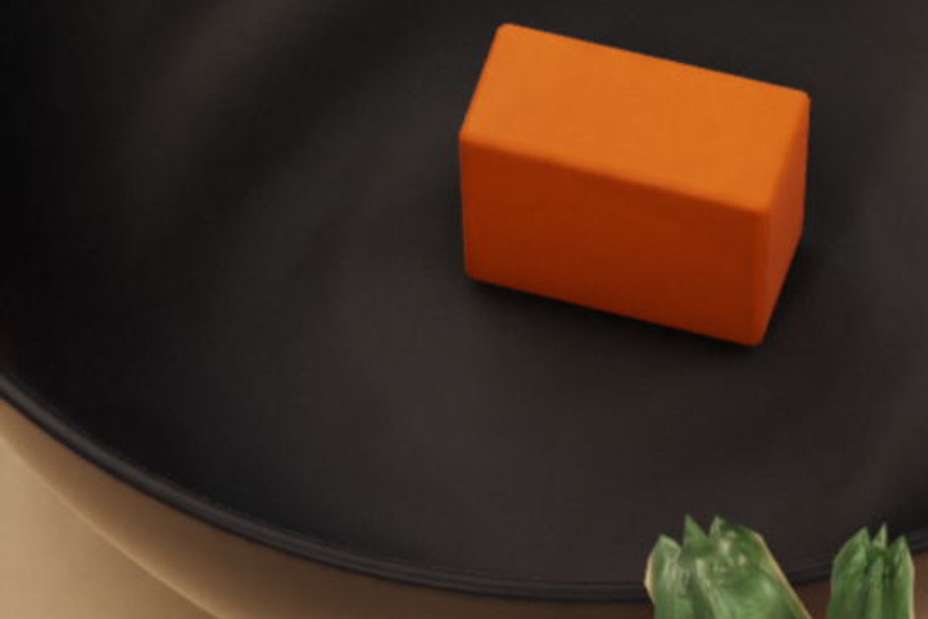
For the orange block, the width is 4.3 centimetres.
